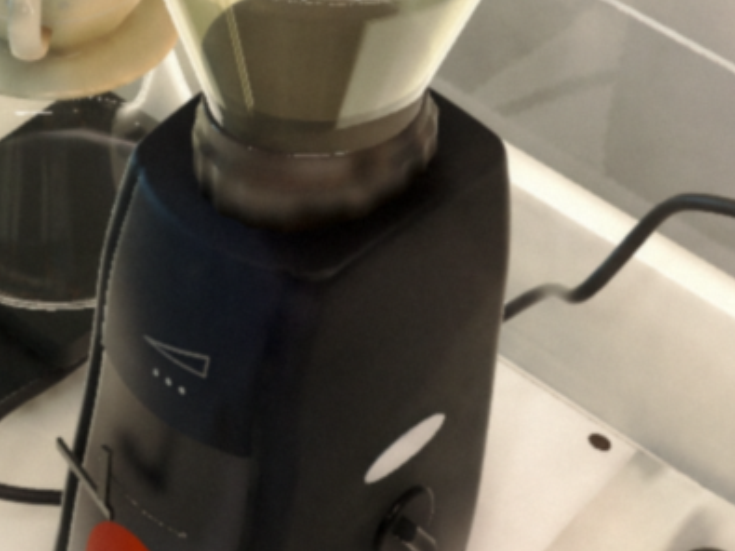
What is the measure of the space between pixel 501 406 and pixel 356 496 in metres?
0.202

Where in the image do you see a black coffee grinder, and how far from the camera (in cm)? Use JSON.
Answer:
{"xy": [367, 257], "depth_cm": 90.8}

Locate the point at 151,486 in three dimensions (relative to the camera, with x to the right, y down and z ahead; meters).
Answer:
(-0.079, 0.077, 0.978)

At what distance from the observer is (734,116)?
40.81 inches

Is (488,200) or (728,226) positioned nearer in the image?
(488,200)

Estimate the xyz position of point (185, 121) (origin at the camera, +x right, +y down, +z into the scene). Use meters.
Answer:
(-0.066, -0.055, 0.962)

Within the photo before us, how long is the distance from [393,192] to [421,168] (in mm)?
15

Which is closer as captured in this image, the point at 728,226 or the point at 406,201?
the point at 406,201

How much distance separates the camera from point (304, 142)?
88.9cm

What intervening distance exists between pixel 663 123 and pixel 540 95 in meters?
0.065

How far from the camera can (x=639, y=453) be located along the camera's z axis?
1.147 metres

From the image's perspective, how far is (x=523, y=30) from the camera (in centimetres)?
109.6

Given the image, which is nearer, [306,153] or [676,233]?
[306,153]

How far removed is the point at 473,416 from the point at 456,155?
13.3 cm

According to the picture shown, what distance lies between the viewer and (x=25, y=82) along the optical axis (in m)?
1.094

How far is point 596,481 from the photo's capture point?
3.745 ft

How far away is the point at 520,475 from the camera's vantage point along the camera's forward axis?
3.747 feet

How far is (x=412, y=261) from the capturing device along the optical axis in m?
0.929
